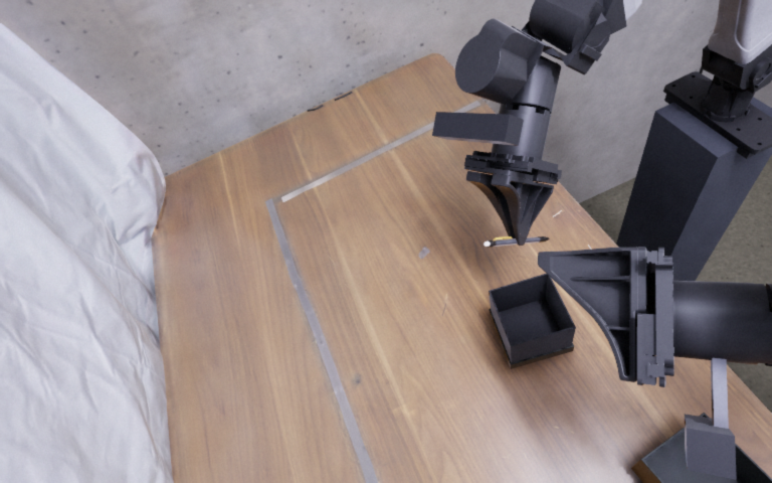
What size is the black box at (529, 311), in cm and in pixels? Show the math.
Actual size ≈ 10.9 cm
Edge pixels: (520, 280), (544, 359)
Size in the image = √((544 − 520)² + (359 − 280)²) = 83 px
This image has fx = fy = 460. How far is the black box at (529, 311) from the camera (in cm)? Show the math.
Distance from the camera = focal length × actual size / size in the image = 460 × 10.9 / 83 = 60.4 cm
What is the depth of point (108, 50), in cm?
84.9
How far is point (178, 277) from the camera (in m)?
0.88
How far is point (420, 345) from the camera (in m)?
0.69
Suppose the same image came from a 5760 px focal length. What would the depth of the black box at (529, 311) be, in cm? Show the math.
Distance from the camera = focal length × actual size / size in the image = 5760 × 10.9 / 83 = 756.4 cm
